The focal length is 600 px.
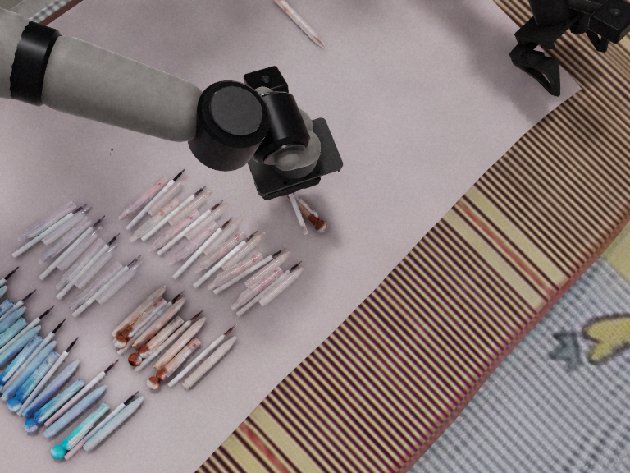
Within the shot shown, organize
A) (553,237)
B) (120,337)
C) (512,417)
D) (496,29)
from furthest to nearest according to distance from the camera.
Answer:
1. (496,29)
2. (553,237)
3. (512,417)
4. (120,337)

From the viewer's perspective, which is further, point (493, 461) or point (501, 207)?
point (501, 207)

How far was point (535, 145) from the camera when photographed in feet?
2.84

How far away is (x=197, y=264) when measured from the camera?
30.89 inches

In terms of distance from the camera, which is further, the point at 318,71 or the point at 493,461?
the point at 318,71

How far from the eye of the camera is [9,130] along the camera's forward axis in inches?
31.24

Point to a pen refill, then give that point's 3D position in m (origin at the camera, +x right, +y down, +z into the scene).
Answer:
(163, 250), at (-0.195, 0.018, 0.778)

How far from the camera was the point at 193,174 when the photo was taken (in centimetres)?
81.1

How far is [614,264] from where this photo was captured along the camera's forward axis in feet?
2.78

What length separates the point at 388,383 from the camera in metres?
0.78

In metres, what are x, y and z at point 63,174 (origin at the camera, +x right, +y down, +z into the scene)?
(-0.328, -0.081, 0.789)

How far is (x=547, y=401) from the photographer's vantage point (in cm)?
79.7

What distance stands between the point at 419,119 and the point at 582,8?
0.799 feet

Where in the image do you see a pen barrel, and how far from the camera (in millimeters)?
(208, 363), 748 millimeters

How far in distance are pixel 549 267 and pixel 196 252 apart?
47.9 centimetres

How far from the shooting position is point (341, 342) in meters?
0.78

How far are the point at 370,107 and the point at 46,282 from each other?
1.610 ft

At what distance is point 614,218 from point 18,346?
0.80 m

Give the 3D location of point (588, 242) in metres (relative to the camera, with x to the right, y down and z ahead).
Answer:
(0.382, 0.009, 0.844)
